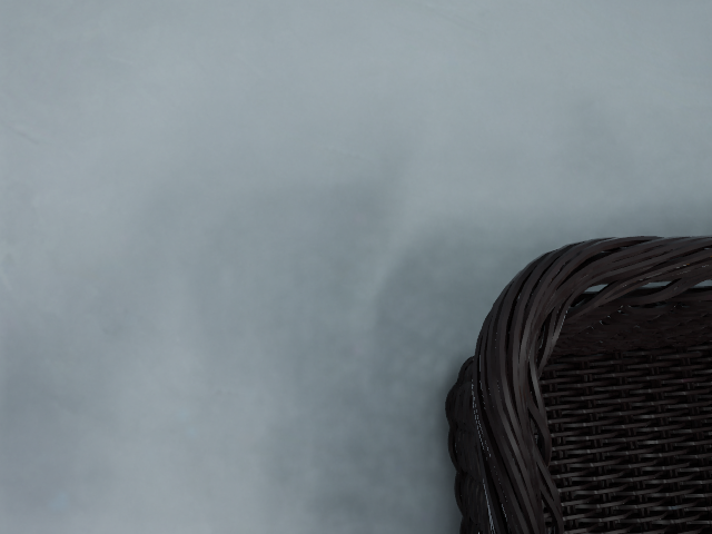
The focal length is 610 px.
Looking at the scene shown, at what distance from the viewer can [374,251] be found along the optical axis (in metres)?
0.275

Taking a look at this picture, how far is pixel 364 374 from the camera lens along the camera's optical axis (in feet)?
0.860

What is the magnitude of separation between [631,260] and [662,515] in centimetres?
16.6

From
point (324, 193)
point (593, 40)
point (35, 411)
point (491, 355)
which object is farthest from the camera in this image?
point (593, 40)

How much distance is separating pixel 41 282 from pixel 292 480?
0.126 metres

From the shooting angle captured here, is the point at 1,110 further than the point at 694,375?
No

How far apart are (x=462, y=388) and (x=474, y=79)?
6.08 inches

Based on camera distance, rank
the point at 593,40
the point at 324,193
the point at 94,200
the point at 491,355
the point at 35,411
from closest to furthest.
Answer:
the point at 491,355 → the point at 35,411 → the point at 94,200 → the point at 324,193 → the point at 593,40

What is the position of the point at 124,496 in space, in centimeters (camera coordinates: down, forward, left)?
(8.7, 23.1, 8.8)

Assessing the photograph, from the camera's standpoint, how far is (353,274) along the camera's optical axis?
0.270m

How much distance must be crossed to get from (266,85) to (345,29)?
0.050 metres

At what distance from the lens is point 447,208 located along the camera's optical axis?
0.945ft

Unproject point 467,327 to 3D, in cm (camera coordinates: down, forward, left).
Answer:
(2.8, 27.8, -5.1)

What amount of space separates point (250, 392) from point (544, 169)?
0.179 metres

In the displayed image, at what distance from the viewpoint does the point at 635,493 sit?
0.892 feet

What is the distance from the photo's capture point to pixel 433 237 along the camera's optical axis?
0.929 ft

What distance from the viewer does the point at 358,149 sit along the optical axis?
0.283 meters

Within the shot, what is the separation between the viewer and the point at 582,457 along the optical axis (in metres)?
0.271

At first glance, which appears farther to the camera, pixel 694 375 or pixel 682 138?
pixel 682 138

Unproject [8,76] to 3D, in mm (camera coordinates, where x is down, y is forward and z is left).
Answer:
(-79, 252, 144)

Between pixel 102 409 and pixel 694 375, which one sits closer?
pixel 102 409

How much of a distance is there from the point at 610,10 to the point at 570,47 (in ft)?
0.124

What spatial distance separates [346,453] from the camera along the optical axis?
25.4 cm
